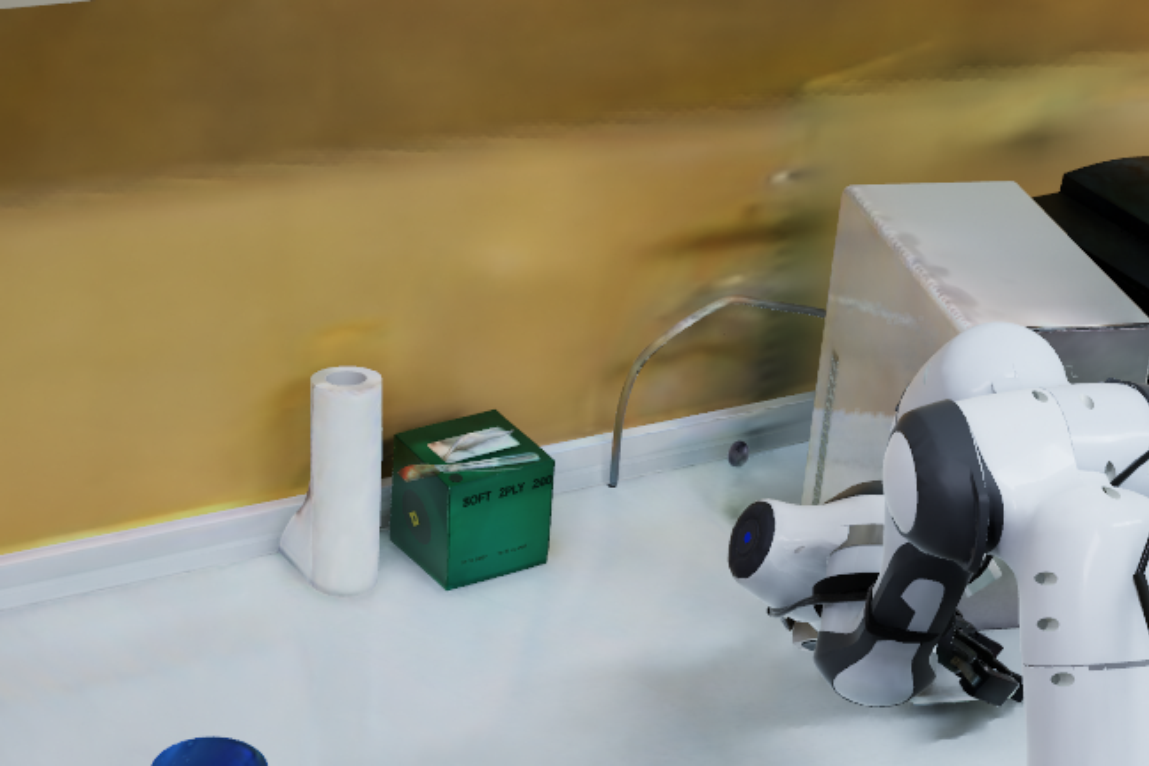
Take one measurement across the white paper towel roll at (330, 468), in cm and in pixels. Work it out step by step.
Real size ≈ 21.9 cm
Edges: (327, 593), (334, 367)
Apparent size = √((334 - 327)² + (593 - 367)²) = 226 px
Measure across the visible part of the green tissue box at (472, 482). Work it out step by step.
Real size ≈ 16.8 cm
Edges: (472, 414), (472, 584)
Apparent size = 584 - 414 = 170 px
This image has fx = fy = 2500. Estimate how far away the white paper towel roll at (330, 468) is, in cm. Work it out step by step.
Depth = focal length · real size / apparent size = 2500 · 21.9 / 226 = 242.3 cm
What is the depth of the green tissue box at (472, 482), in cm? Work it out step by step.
Depth = focal length · real size / apparent size = 2500 · 16.8 / 170 = 247.1 cm
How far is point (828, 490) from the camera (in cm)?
244.3
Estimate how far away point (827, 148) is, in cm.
259.1
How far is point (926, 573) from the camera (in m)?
1.85
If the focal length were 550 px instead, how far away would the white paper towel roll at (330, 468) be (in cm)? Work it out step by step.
Depth = focal length · real size / apparent size = 550 · 21.9 / 226 = 53.3 cm
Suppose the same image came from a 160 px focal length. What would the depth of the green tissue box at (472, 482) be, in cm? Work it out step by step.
Depth = focal length · real size / apparent size = 160 · 16.8 / 170 = 15.8 cm
